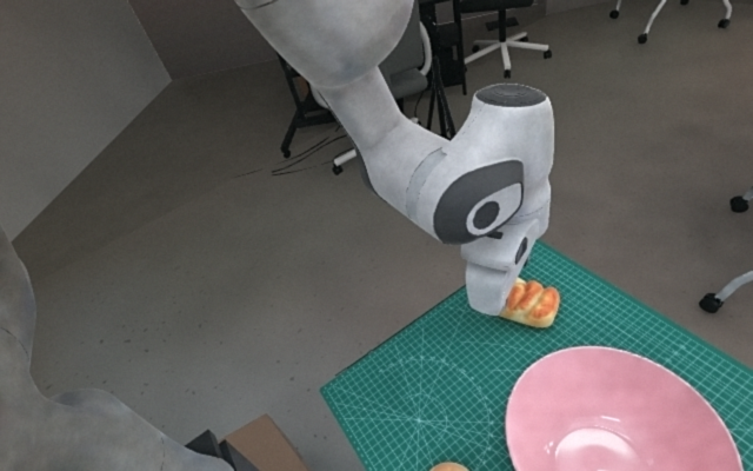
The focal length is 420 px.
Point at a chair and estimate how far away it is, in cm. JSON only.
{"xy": [710, 305], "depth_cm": 136.2}
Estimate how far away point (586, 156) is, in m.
2.11
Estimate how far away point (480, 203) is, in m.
0.40
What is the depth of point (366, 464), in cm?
53.3
